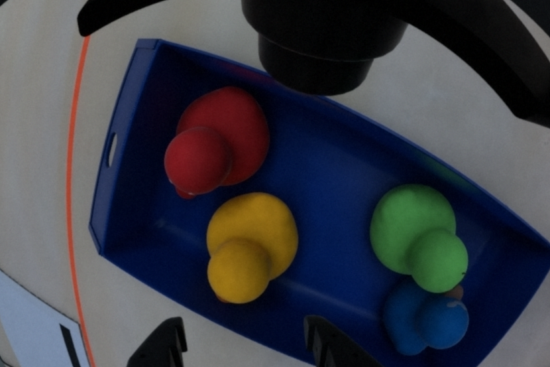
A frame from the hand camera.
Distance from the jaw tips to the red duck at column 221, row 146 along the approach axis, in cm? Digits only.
3.4
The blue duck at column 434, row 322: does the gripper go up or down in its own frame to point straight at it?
down
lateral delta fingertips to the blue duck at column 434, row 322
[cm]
7.7 right
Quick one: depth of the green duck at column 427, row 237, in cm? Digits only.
10.1
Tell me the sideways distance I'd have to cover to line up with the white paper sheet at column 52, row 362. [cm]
26.7 left
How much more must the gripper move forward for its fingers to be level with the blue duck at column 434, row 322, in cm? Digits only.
1.0
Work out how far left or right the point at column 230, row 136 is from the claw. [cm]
1.3 left
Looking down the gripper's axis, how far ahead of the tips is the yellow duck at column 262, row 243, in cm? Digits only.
4.0
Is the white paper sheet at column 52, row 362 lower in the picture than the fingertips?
yes
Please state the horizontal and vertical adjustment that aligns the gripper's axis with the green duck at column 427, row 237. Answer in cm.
6.9 right / 2.1 up
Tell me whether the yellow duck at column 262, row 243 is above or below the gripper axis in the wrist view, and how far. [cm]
1.2 up
